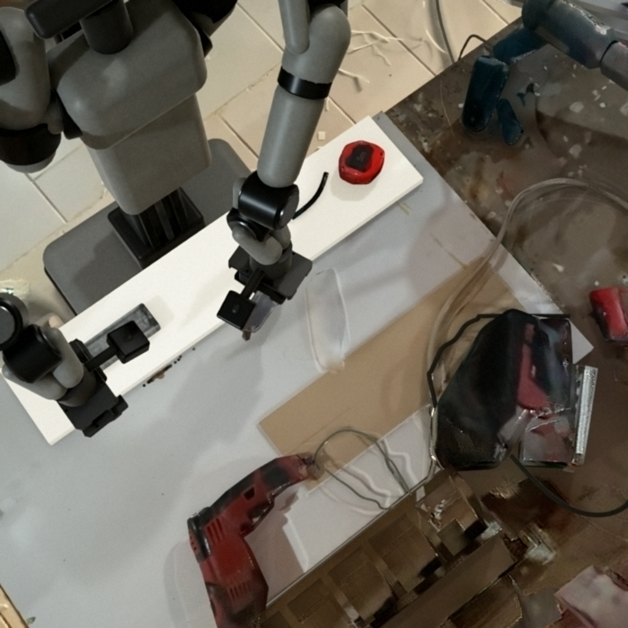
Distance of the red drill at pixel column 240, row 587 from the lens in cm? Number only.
151
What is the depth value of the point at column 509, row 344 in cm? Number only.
160
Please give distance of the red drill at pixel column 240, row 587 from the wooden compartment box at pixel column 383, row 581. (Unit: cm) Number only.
20
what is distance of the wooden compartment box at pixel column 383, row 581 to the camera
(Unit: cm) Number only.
156
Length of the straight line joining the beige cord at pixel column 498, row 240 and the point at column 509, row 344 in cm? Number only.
19
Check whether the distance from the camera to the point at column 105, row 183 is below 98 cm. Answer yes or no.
no
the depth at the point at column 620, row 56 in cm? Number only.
169
